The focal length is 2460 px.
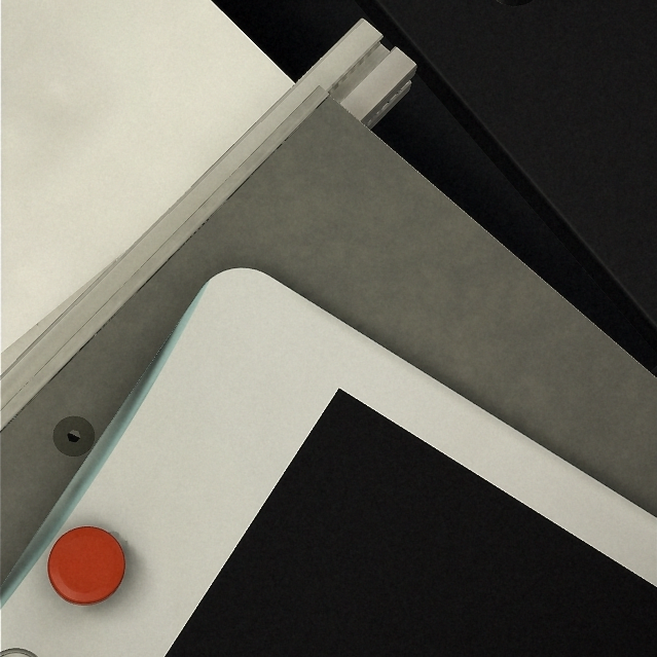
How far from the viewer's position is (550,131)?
1.38 metres

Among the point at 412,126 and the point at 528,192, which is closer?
the point at 528,192

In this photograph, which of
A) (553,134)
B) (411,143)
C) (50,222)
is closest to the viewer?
(50,222)

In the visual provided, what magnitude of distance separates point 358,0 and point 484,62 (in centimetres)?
8.3

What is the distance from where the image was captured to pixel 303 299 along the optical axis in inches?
40.00

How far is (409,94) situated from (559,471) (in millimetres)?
1067

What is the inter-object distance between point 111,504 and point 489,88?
478mm

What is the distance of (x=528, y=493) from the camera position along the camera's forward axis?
1.00 m

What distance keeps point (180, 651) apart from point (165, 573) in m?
0.03

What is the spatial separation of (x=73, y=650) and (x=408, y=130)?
3.665 ft

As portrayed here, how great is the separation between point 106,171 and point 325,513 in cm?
35.0

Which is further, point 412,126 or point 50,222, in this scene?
point 412,126

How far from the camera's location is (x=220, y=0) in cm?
207.0

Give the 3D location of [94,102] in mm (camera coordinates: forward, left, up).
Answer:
(1292, 123, 119)

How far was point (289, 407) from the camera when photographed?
1003 mm

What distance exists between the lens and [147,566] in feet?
3.21

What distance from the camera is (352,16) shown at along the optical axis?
205.6cm

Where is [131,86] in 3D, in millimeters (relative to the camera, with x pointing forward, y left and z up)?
(1297, 104, 127)

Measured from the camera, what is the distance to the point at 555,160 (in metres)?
1.37

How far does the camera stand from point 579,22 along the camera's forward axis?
1.40m

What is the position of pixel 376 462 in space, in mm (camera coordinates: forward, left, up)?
(1000, -20, -54)

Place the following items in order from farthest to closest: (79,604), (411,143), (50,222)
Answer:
(411,143)
(50,222)
(79,604)

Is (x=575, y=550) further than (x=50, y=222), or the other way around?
(x=50, y=222)
